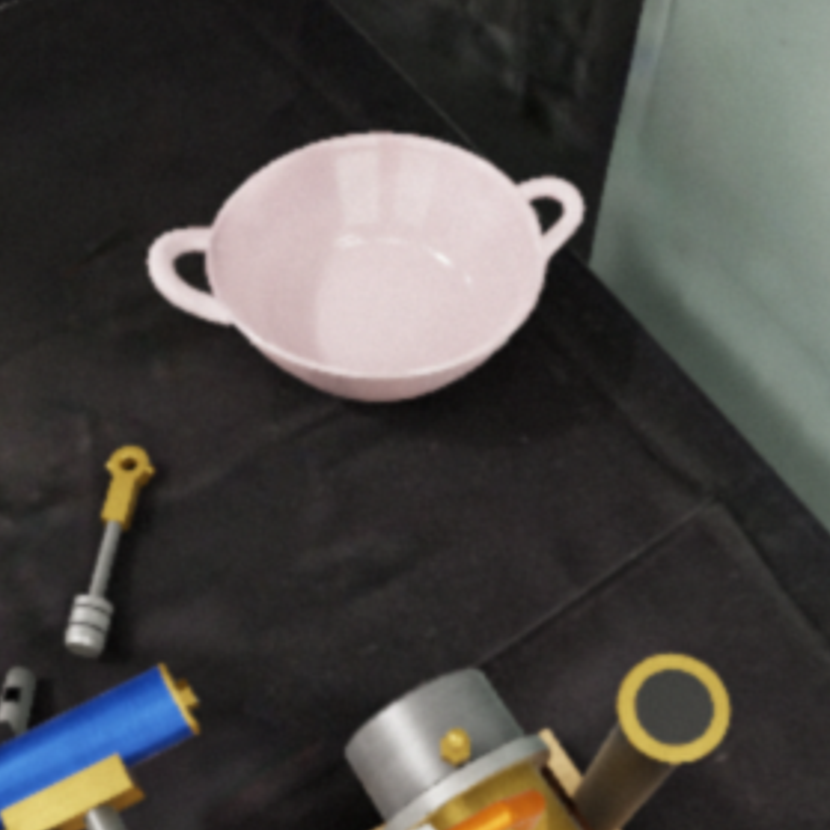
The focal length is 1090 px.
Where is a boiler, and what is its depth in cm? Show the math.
Location: (447, 715)
Endpoints: (360, 778), (496, 696)
Size in pixels = √((496 − 360)² + (778 − 696)²) = 159 px
Physical size ≈ 5.4 cm
Depth = focal length × physical size / size in pixels = 1090 × 5.4 / 159 = 37.0 cm
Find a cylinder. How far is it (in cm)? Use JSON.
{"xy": [19, 789], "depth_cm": 33.1}
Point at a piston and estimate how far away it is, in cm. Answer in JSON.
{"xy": [90, 629], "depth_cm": 46.3}
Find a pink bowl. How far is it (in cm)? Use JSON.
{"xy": [412, 287], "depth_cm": 57.2}
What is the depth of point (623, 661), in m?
0.49
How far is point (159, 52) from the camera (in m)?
0.72
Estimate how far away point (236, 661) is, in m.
0.48
